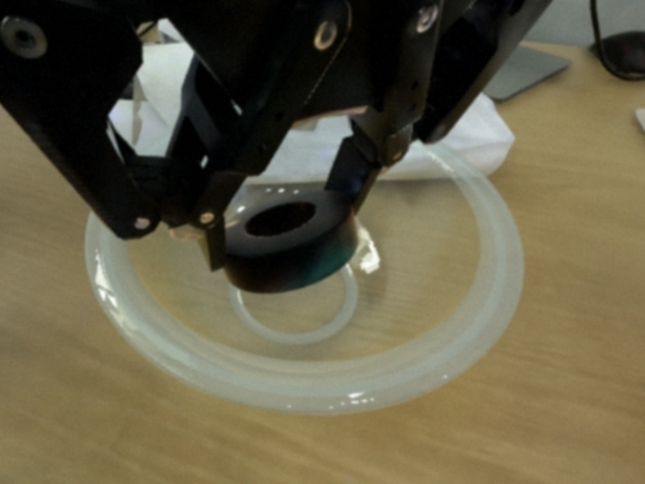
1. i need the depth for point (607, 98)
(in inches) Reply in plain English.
Its depth is about 17.7 inches.
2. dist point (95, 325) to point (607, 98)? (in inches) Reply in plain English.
The distance is about 23.3 inches.
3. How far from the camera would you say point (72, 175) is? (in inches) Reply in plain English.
Maybe 2.2 inches.
